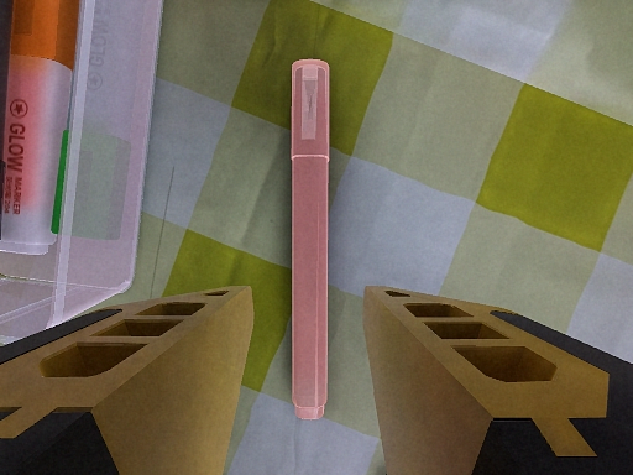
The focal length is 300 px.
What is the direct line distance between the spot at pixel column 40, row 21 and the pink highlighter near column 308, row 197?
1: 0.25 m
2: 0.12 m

2

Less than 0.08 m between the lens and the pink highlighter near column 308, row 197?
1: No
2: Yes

1

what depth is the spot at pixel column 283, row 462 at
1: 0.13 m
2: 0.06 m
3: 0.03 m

1

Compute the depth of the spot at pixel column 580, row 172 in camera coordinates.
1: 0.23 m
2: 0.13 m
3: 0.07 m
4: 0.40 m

2

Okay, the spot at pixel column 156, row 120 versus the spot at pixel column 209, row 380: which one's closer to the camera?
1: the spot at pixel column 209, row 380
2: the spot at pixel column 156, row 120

1

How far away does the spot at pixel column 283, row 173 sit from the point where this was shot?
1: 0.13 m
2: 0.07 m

1

